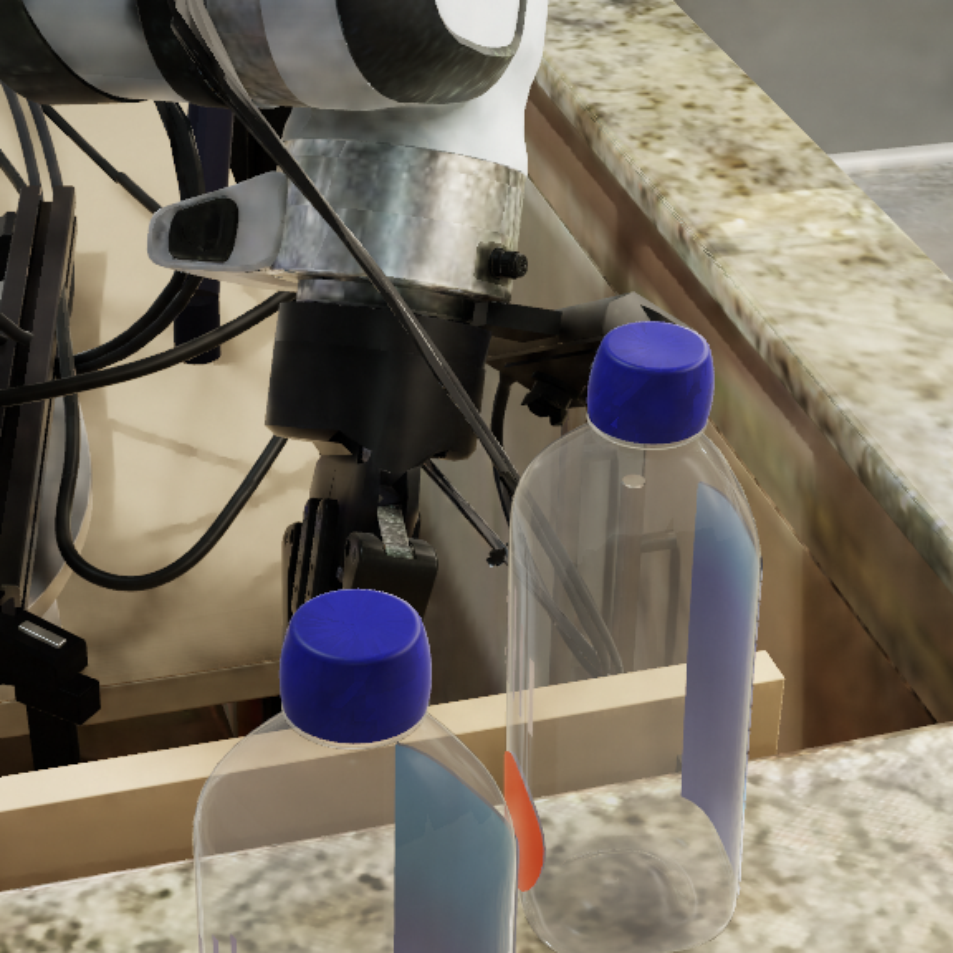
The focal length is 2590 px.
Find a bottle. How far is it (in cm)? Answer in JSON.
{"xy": [619, 551], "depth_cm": 64.7}
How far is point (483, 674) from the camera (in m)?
1.643
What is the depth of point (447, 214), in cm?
88.3
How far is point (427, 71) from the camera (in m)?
0.820
